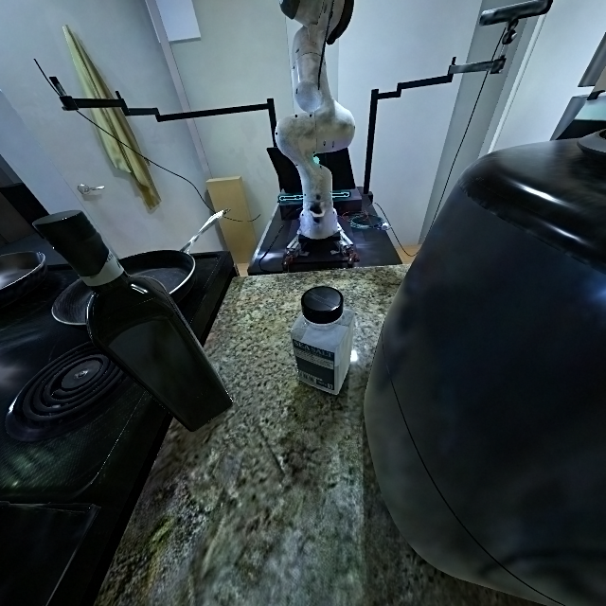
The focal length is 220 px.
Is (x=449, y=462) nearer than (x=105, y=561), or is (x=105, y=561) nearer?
(x=449, y=462)

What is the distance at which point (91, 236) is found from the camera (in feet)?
0.593

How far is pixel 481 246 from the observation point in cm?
11.0

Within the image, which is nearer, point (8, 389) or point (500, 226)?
point (500, 226)

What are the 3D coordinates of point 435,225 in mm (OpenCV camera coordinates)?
(95, -55, 160)

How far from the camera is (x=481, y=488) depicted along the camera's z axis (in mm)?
108

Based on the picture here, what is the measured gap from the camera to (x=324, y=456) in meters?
0.298

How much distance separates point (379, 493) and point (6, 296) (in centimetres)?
85.5

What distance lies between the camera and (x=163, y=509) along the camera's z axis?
0.272m

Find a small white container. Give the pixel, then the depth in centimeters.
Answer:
(333, 340), 28.1 centimeters

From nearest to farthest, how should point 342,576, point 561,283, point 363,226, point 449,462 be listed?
1. point 561,283
2. point 449,462
3. point 342,576
4. point 363,226

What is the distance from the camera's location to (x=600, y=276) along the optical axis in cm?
6.8

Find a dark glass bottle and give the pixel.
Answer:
(114, 315)

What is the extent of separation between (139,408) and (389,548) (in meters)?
0.344

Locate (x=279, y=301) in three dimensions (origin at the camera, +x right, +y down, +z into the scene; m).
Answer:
(-0.057, -0.004, 0.551)

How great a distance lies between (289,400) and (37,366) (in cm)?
45.1

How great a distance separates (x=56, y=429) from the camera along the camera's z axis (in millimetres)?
303

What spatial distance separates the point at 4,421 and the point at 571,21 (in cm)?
275.0

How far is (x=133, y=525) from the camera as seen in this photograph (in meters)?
0.264
